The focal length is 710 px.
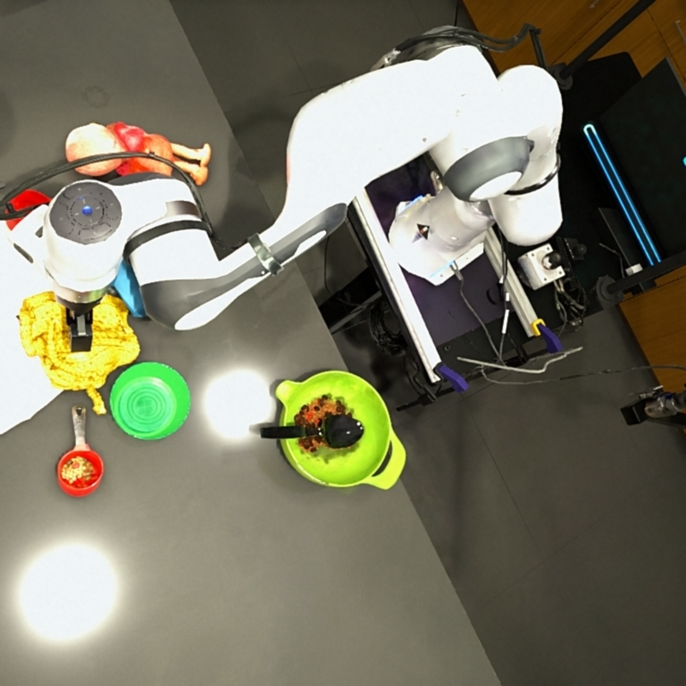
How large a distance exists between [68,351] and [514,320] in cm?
94.1

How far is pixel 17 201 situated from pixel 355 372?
1.362m

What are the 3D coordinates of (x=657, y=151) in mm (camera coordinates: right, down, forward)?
(696, -423, 1570)

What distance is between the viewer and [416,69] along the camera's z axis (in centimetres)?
76.2

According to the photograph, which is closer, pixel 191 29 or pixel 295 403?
pixel 295 403

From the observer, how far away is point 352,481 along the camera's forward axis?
3.815 feet

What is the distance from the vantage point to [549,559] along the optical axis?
2.422 meters

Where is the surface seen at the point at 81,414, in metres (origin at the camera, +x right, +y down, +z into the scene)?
(-0.394, 0.107, 1.071)

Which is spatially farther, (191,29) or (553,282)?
(191,29)

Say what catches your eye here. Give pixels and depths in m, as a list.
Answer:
- green bowl (360, 392): 1.216 m
- stop button (550, 261): 1.527 m
- black spoon (335, 430): 1.212 m
- red measuring cup (83, 449): 1.041 m
- green container (159, 399): 1.131 m

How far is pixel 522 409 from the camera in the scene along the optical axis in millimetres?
2533

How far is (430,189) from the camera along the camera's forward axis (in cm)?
154.3

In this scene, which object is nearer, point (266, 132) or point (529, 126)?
point (529, 126)

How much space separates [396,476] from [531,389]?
151.8cm

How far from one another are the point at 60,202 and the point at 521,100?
0.553 m

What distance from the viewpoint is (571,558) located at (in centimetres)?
245.6

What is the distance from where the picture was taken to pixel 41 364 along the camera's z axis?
1.047m

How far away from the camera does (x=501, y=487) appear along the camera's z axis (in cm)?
241.8
